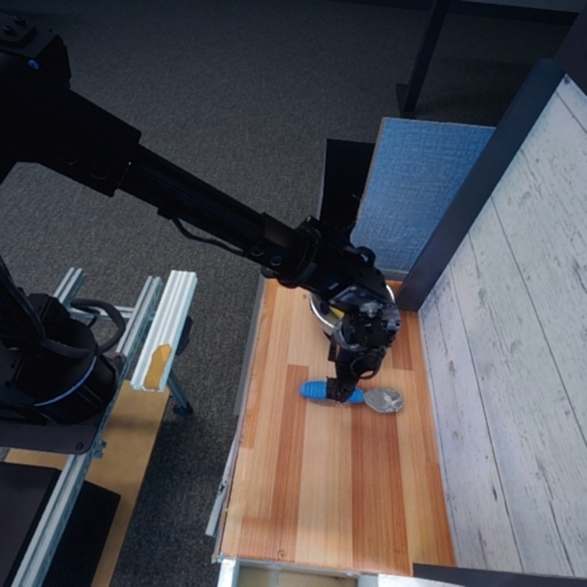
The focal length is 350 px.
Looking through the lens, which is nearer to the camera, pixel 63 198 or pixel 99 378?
pixel 99 378

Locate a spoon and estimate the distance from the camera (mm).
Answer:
(389, 397), 463 mm

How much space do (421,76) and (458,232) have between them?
72.09 inches

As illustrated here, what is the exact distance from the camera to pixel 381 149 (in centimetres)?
45.5

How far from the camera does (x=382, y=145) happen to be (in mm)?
450

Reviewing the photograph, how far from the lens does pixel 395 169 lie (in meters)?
0.474

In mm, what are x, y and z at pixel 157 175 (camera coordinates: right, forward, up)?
(-72, 186, 63)

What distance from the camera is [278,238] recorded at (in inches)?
8.96

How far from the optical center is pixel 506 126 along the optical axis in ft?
1.038

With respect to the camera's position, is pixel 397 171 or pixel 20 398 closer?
pixel 20 398

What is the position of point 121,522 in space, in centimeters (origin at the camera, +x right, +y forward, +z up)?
(-32.3, 65.9, -43.0)

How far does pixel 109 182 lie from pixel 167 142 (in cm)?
175.8

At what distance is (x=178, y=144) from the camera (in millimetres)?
1713

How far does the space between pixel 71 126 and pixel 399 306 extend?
47.9cm

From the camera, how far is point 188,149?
1690mm

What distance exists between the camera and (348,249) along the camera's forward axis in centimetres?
26.7

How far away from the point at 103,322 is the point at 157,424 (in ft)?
1.607

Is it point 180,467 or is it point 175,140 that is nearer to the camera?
point 180,467
